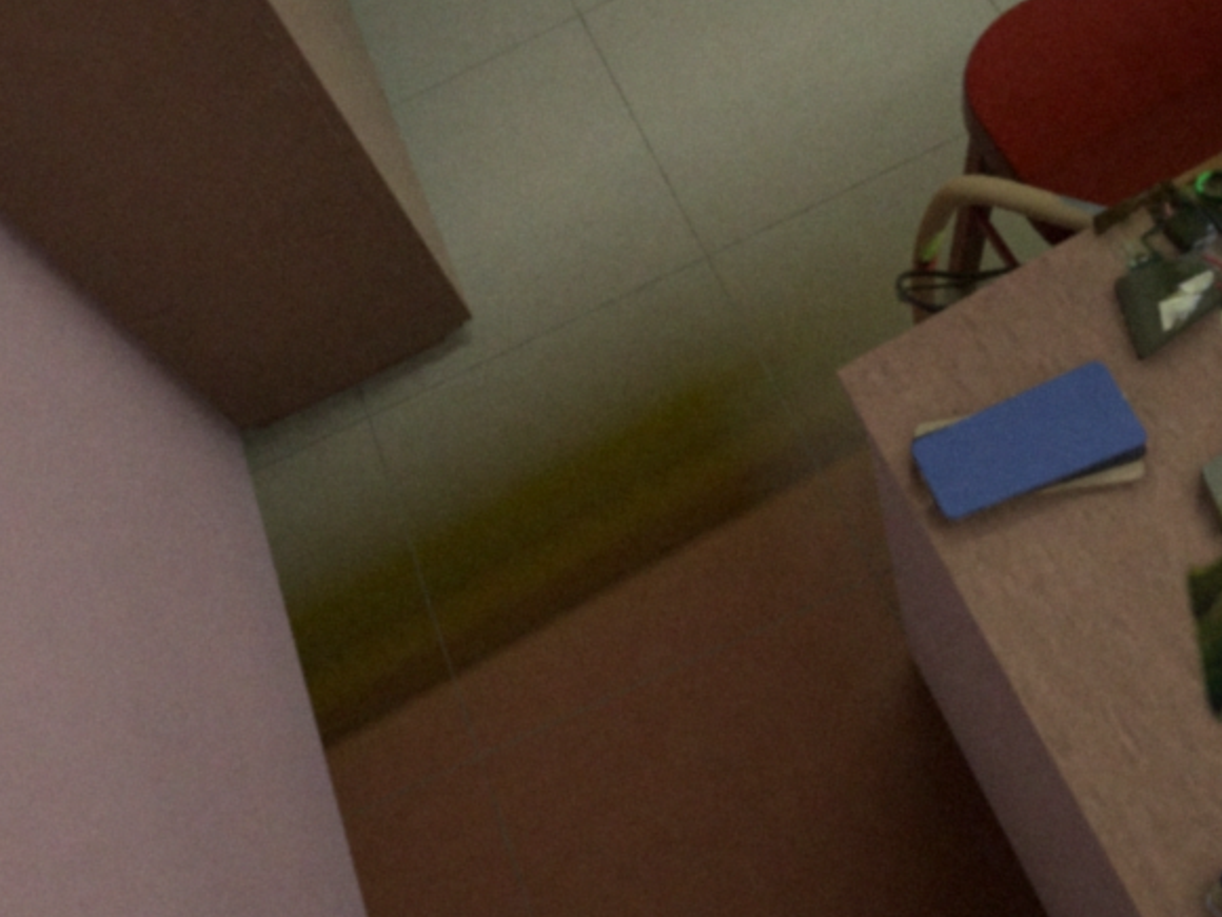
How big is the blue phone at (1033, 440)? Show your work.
Actual span ≈ 16.7 cm
Opposite edges: (929, 488), (1124, 400)
Span in pixels = √((1124 − 929)² + (488 − 400)²) = 214 px
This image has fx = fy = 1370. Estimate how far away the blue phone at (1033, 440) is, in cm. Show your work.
Depth = focal length × actual span ÷ span in pixels = 1370 × 16.7 ÷ 214 = 106.9 cm
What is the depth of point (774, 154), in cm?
222.6
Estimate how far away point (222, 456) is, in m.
2.140
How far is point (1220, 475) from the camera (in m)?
1.039
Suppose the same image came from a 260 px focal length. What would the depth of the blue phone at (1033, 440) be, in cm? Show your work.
Depth = focal length × actual span ÷ span in pixels = 260 × 16.7 ÷ 214 = 20.3 cm
